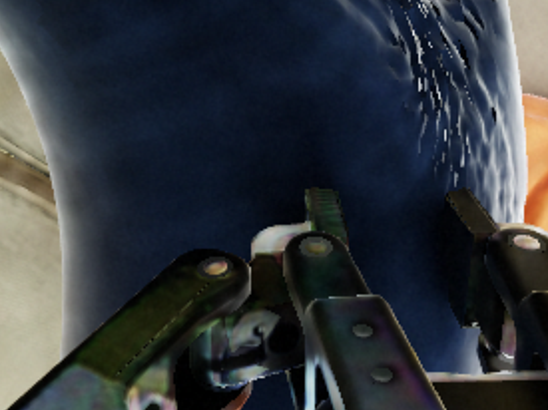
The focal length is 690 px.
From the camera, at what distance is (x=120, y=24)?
6.39 inches

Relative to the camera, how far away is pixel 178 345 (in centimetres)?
10.6

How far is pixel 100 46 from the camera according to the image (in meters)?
0.17

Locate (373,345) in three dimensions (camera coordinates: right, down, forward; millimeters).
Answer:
(13, 18, 95)

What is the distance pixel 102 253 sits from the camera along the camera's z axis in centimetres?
19.0

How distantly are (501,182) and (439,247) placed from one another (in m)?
0.03

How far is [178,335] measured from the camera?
106 mm

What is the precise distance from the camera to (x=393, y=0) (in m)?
0.16

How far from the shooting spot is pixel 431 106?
15.2cm

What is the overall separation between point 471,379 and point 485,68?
0.302ft

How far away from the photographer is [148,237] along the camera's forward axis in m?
0.18

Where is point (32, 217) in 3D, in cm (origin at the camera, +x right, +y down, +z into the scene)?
(-14.4, 0.6, 41.0)

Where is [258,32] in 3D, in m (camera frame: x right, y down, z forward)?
(-0.004, -0.039, 0.148)

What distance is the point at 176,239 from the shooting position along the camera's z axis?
0.17 m

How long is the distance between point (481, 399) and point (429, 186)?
0.06m
